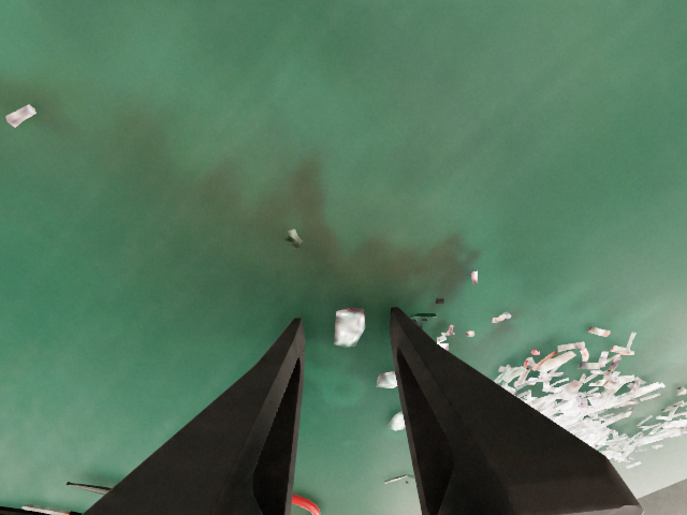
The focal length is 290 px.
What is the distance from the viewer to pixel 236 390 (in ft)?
0.23

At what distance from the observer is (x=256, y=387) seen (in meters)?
0.07

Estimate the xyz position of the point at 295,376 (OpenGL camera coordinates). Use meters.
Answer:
(-0.016, -0.046, -0.101)

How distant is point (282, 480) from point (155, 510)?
0.171 feet

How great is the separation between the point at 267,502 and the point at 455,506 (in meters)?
0.05

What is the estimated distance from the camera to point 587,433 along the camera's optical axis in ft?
0.47

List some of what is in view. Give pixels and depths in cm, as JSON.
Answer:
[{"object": "whitish scrap", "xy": [351, 321], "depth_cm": 11.1}]

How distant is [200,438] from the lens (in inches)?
2.15

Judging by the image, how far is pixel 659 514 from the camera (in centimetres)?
32.3

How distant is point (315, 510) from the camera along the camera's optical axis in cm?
17.7

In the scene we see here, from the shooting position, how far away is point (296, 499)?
0.561ft

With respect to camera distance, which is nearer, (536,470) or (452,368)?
(536,470)

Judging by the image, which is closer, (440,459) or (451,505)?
(451,505)

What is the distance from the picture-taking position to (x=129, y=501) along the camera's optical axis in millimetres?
44

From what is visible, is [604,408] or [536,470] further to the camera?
[604,408]

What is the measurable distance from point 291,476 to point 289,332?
4.3cm

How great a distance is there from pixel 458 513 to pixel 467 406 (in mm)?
22

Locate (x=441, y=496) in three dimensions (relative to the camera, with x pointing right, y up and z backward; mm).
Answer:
(28, -70, -76)
